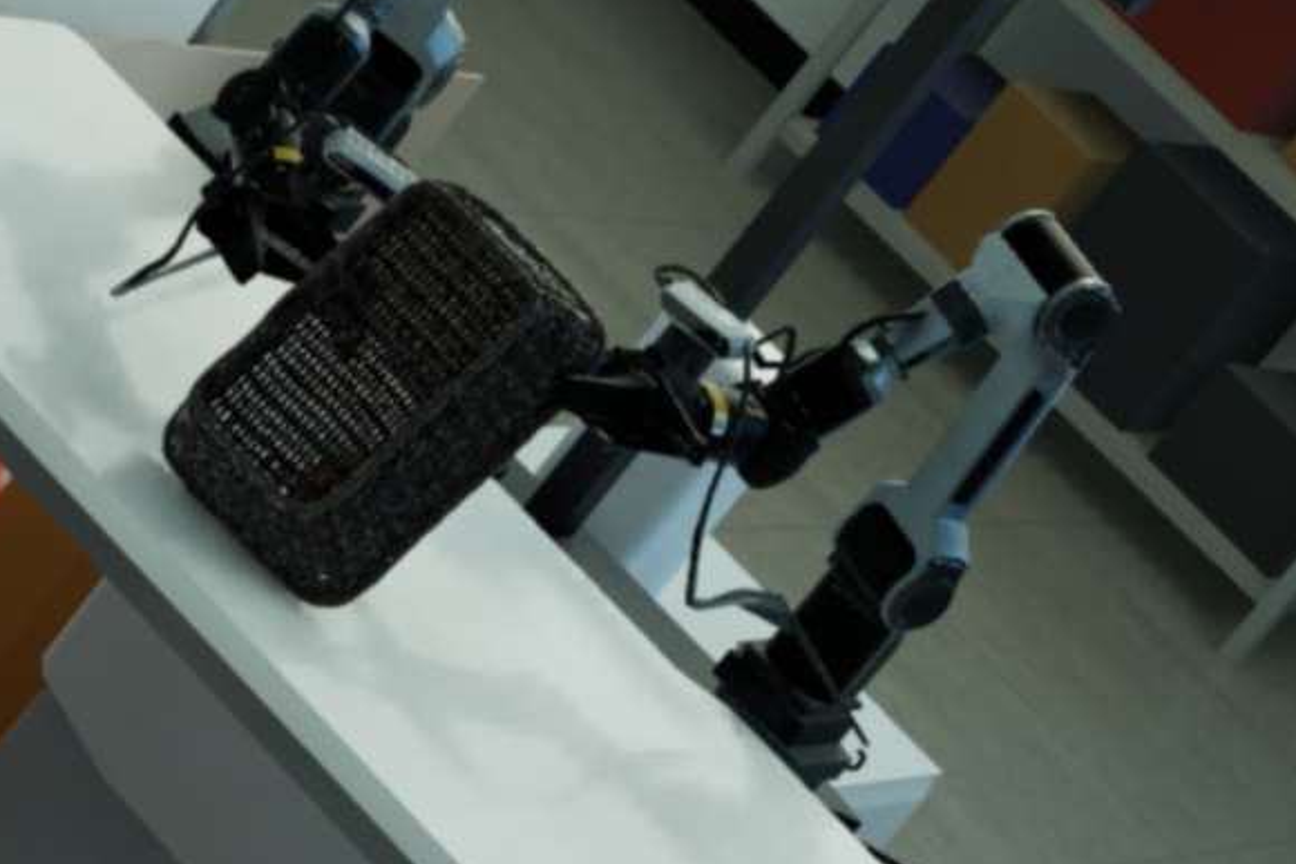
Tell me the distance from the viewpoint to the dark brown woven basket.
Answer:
4.51 metres
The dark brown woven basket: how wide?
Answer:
0.20 metres
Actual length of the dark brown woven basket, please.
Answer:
0.30 metres
